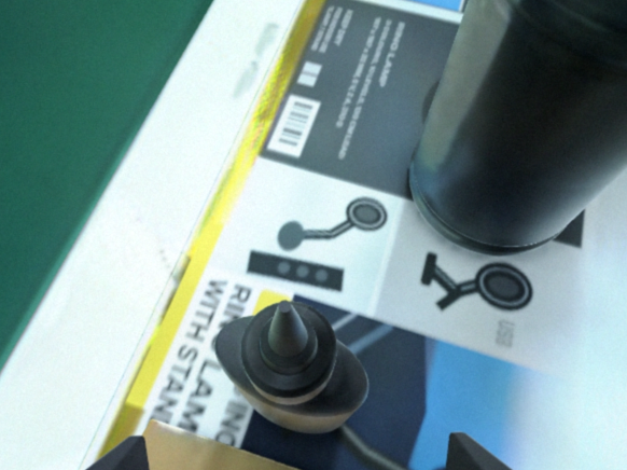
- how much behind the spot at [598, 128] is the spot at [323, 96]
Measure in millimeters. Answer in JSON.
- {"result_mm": 147}
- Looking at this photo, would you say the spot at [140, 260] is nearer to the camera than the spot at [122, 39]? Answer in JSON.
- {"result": true}
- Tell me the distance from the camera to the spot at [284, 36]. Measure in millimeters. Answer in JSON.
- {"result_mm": 333}
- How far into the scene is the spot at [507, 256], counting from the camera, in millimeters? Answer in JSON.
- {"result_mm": 263}
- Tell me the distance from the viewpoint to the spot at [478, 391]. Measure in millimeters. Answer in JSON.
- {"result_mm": 239}
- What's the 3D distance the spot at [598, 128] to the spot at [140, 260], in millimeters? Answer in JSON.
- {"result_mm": 214}
